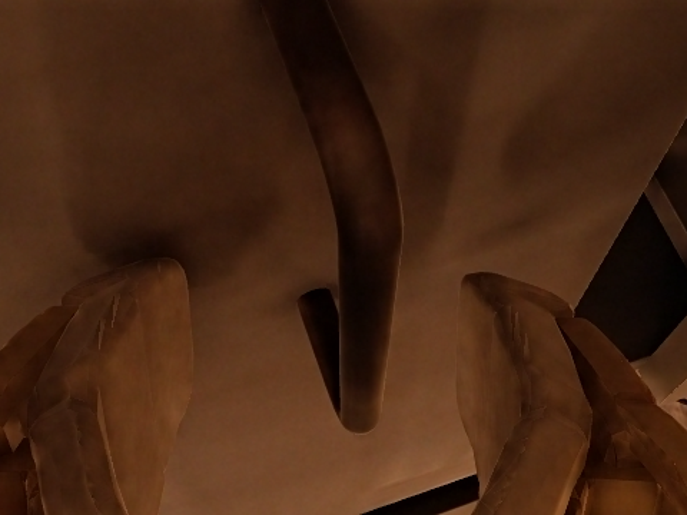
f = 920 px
Out of the point at 155,478 and the point at 524,272, which is closer in? The point at 155,478
between the point at 524,222 and the point at 73,63 which is further from camera The point at 524,222
Along the viewing direction, how far away is the point at 385,212 in mm? 94 mm
From where this photo was taken, how far away is the point at 608,89 in mm? 148 mm
What's the range from the camera to the point at 304,462 in mm? 295 mm
How far apart, point to point, are the point at 155,478 and the point at 385,212 in mm? 63 mm
